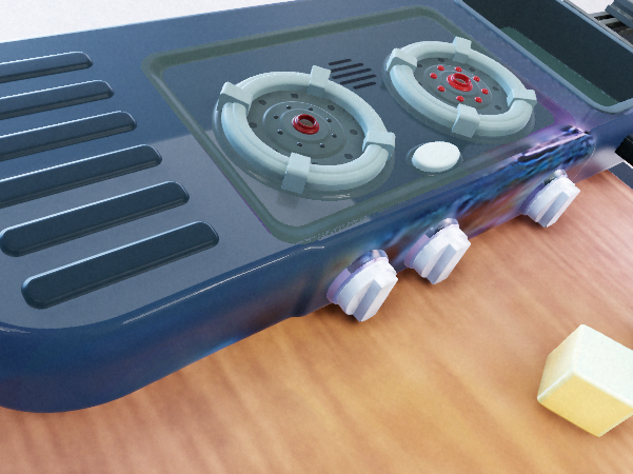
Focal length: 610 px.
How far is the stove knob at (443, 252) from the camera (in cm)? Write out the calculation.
True size ~ 2.8 cm
Opposite edges: (421, 276), (463, 233)
Size in pixels = sqrt((463 - 421)**2 + (276 - 233)**2) = 60 px
Distance from the camera = focal length * true size / size in pixels = 610 * 2.8 / 60 = 28.5 cm
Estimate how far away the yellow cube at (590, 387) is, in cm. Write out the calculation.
True size ~ 4.0 cm
Opposite edges: (571, 423), (616, 342)
Size in pixels = sqrt((616 - 571)**2 + (423 - 342)**2) = 93 px
Distance from the camera = focal length * true size / size in pixels = 610 * 4.0 / 93 = 26.2 cm
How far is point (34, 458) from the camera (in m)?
0.207
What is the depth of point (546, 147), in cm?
32.5
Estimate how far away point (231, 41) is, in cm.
32.8
